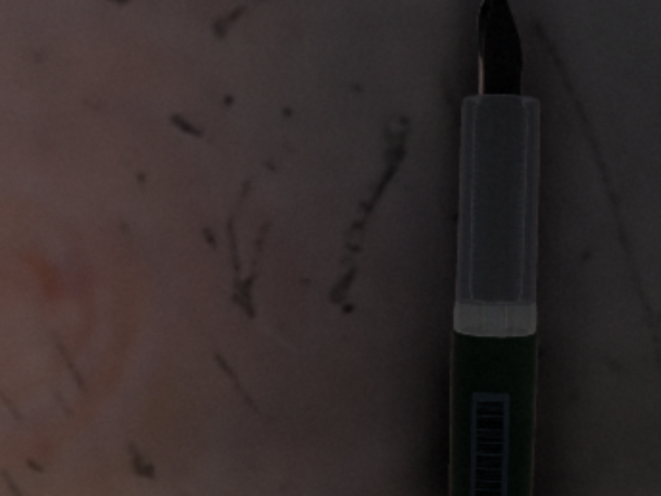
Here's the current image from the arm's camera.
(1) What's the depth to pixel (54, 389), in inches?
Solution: 5
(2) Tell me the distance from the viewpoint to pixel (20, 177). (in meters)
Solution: 0.13
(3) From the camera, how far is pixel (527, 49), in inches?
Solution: 5
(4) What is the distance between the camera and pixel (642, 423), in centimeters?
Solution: 12
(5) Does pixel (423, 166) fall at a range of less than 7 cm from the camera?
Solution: no
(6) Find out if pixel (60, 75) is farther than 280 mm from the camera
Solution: no
